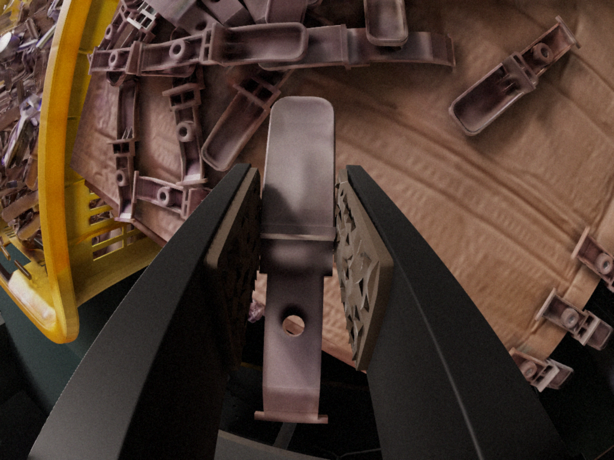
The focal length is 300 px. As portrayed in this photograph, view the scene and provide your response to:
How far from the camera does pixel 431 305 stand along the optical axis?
0.098 ft

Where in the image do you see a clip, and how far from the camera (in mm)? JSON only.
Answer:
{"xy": [306, 253], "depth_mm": 82}

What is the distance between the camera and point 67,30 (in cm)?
14.6

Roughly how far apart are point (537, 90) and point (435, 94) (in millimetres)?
63

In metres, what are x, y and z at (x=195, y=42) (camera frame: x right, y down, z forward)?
(-0.060, -0.101, 0.130)

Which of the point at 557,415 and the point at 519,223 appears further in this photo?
the point at 557,415

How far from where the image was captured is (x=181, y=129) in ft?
0.503

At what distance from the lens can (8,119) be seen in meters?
0.255

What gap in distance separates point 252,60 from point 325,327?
152 millimetres

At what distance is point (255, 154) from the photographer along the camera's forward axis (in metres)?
0.160

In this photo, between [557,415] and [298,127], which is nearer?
[298,127]

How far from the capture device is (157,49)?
0.446ft

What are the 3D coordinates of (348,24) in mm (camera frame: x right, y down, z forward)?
(22, -109, 131)

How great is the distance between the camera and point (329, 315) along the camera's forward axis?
0.558 feet

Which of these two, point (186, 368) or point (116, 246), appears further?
point (116, 246)

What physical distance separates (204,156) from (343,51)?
0.093 metres

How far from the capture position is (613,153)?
10.7cm

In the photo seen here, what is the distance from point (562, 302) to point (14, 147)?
1.852 ft
